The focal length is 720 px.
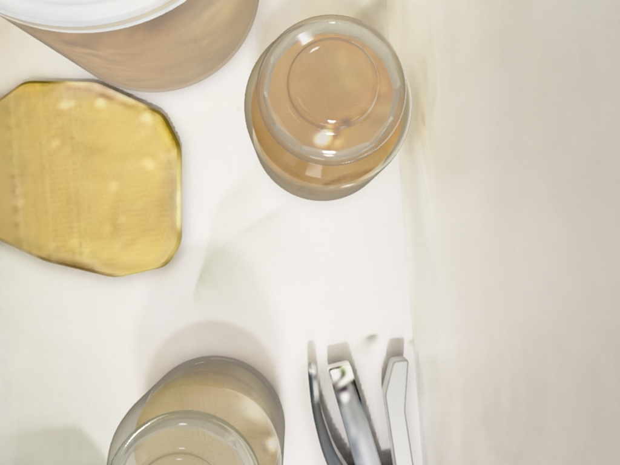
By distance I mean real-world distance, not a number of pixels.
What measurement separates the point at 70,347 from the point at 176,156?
0.415 ft

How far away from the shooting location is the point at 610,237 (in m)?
0.140

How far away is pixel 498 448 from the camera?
0.239m

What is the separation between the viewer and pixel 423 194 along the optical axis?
1.137ft

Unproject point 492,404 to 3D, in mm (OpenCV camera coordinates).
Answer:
(62, 58, 243)

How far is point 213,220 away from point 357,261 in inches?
3.44

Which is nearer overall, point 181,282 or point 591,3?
point 591,3

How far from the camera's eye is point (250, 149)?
0.421m

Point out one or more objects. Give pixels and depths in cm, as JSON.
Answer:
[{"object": "flat yellow slab", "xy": [65, 211], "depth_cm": 41.1}]

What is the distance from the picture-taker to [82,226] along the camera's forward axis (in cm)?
41.1

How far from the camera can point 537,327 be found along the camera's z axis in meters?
0.189

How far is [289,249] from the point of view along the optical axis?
42.0 cm

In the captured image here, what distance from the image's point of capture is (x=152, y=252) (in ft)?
1.349

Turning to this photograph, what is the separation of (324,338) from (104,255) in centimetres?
13.5

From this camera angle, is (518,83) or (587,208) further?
(518,83)

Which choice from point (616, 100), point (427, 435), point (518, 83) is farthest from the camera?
point (427, 435)

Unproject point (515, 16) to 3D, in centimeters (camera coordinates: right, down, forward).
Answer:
(5.4, -5.7, 18.8)

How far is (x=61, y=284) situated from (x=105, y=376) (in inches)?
2.33
